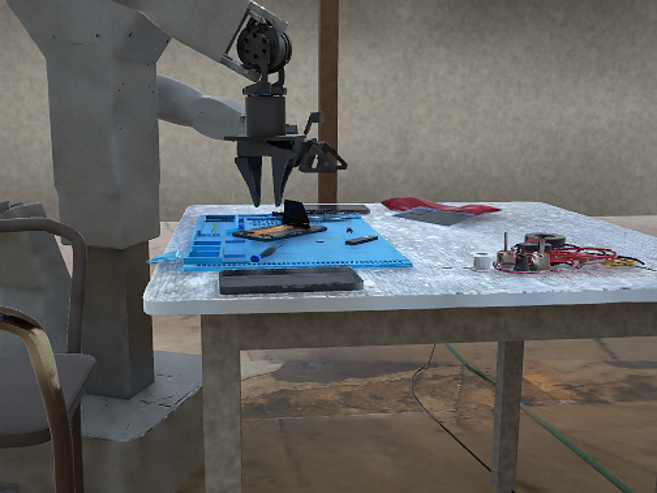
Next, the distance between the blue edged black slab at 433,217 and the black phone case at 269,282. Tell me briefly.
The distance is about 0.58 m.
Say the depth of the red zip pouch at 481,209. Tell me briefly.
It's 1.40 m away.
Depth reading at the black phone case at 269,282? Tell me briefly.
About 0.87 m from the camera.
Any idea how far the open black phone at 262,234 is from pixel 0,367? Tell me briefly.
Close to 0.53 m.
Which lies at the greater depth: the open black phone at 262,234 or the blue edged black slab at 433,217? Tell me briefly.
The blue edged black slab sits farther back.
Distance of the dark rectangular slab at 292,215 from the lens? Tell me briefly.
1.20 m.
Range to pixel 46,51? Tell me briefly.
I'd say 1.46 m.
